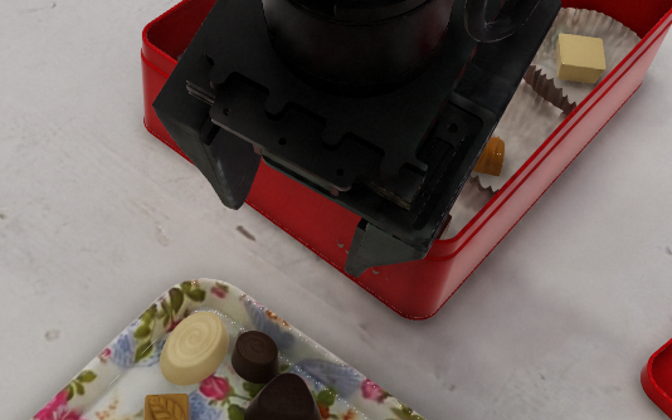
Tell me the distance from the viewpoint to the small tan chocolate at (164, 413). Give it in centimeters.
41.4
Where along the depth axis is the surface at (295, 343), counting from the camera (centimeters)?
45.2
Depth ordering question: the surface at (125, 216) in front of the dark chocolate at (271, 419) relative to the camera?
No
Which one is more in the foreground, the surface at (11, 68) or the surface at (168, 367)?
surface at (168, 367)
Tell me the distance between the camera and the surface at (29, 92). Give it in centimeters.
54.6
